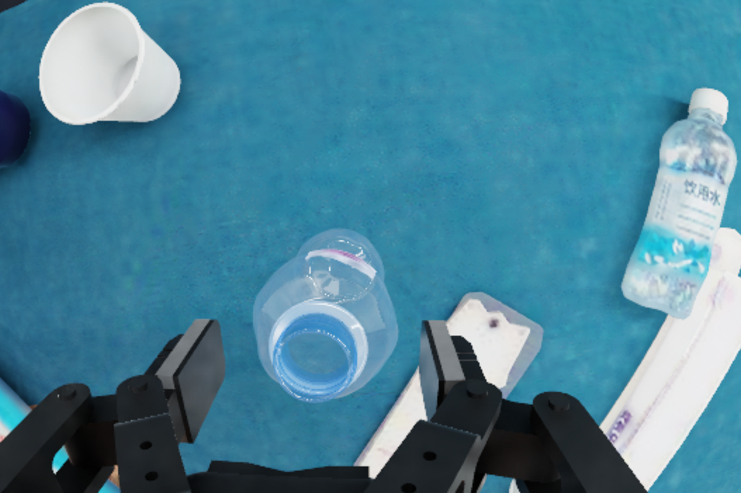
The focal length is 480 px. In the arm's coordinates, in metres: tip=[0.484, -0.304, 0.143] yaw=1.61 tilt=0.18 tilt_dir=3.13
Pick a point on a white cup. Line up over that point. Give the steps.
White cup: pixel (139, 84)
Where the gripper would land: (342, 263)
Offset right in the picture ≈ -0.112 m
Offset up in the picture ≈ 0.114 m
Picture right, in the arm's axes = (cos(yaw), sin(yaw)) = (cos(1.61), sin(1.61)) = (-0.039, 0.999)
Picture up, in the arm's axes = (-sin(yaw), cos(yaw)) = (-0.999, -0.039)
Move = offset right * picture right + offset up * picture up = -0.112 * (-0.039, 0.999) + 0.114 * (-0.999, -0.039) = (-0.110, -0.116) m
Goal = tip + move = (0.484, -0.304) + (-0.110, -0.116) = (0.374, -0.420) m
Length of the move = sqrt((-0.110)^2 + (-0.116)^2) = 0.160 m
Lined up before moving (within 0.02 m)? 0.160 >= 0.02, so no
